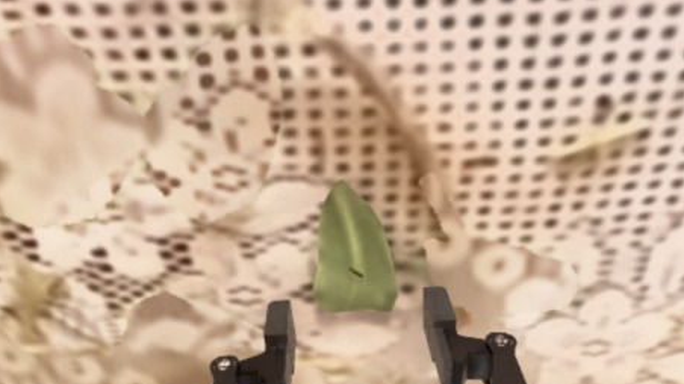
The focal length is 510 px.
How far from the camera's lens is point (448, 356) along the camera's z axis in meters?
0.152

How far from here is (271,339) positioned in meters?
0.162

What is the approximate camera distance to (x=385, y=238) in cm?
18.4

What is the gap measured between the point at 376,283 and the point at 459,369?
5.1 cm

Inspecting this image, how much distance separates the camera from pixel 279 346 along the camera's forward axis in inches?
6.34

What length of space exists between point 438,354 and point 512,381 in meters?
0.026

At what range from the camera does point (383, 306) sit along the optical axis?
0.199 meters

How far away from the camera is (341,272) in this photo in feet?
0.634

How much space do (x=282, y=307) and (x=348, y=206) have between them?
42 mm

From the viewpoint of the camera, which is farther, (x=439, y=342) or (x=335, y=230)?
(x=335, y=230)

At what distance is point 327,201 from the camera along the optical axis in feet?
0.597

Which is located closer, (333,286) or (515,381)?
(515,381)

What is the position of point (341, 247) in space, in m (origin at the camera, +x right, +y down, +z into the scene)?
(0.000, 0.021, 0.189)

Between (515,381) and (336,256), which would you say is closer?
(515,381)

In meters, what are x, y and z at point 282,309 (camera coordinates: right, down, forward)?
(-0.021, 0.041, 0.173)

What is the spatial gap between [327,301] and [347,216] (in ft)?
0.128

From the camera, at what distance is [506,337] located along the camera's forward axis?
0.503ft
